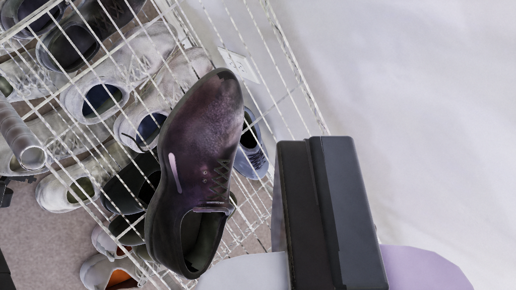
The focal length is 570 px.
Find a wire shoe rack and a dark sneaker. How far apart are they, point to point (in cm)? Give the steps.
Wire shoe rack: pixel (9, 119), depth ≈ 49.6 cm
Dark sneaker: pixel (195, 165), depth ≈ 81.1 cm
Offset in the image plane ≈ 13.8 cm
Depth offset = 81.1 - 49.6 = 31.5 cm
Straight-line distance = √(offset in the image plane² + depth offset²) = √(13.8² + 31.5²) = 34.4 cm
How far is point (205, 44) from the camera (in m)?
1.354
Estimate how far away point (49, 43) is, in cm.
105.9
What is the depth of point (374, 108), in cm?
90.9
